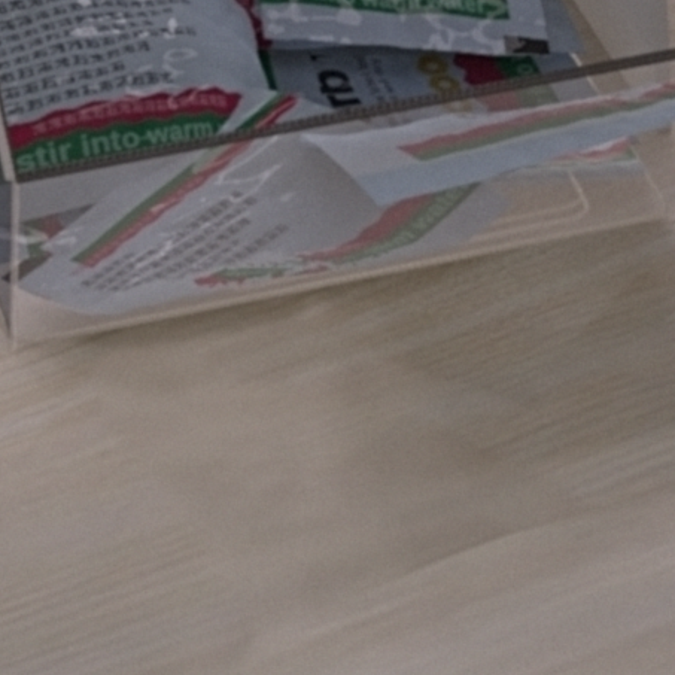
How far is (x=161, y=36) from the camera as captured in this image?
0.633 metres

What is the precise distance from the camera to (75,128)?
2.046ft

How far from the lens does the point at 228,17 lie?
2.123 feet

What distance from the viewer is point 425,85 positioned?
0.654m

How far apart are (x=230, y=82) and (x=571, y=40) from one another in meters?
0.075

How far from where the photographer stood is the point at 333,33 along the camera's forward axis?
25.38 inches

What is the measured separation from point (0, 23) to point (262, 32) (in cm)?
4.8

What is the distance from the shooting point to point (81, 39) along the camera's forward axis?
63.5 cm

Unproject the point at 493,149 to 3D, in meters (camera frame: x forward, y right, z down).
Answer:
(0.575, 0.026, -0.031)

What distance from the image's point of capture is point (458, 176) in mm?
567

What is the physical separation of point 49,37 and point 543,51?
9.0 centimetres

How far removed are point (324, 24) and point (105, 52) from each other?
42mm

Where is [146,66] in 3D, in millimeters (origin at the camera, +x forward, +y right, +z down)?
(628, -34, -48)

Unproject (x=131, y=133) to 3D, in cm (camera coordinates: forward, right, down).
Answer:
(62.3, -3.6, -3.6)

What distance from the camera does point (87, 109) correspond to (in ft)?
2.049

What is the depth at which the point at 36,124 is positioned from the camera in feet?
2.053

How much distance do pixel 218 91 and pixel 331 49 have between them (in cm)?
3.7

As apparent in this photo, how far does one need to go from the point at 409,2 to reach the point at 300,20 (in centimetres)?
2.1
